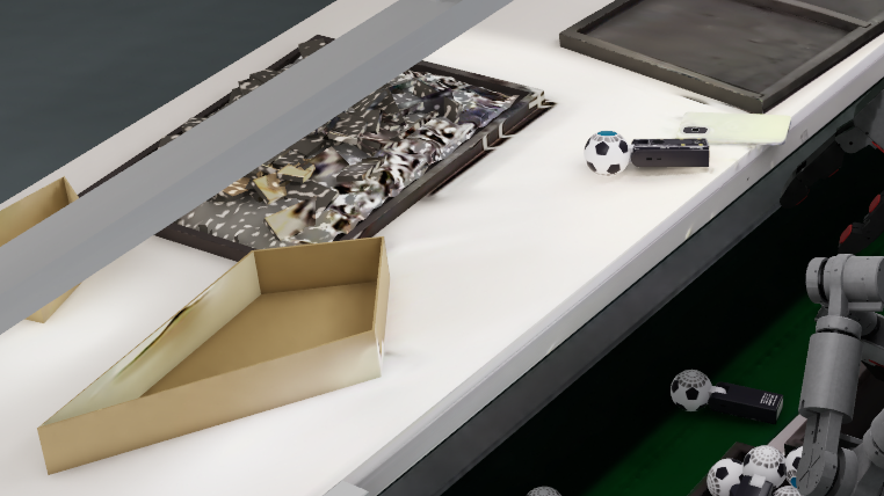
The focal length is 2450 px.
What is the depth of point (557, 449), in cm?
378.1
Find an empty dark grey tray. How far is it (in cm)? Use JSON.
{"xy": [805, 22], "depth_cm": 379.6}
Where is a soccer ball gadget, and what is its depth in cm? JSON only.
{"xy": [606, 162], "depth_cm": 341.2}
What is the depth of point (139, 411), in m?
2.954
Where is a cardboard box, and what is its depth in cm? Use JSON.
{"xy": [304, 347], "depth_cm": 313.4}
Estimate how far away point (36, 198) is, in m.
3.414
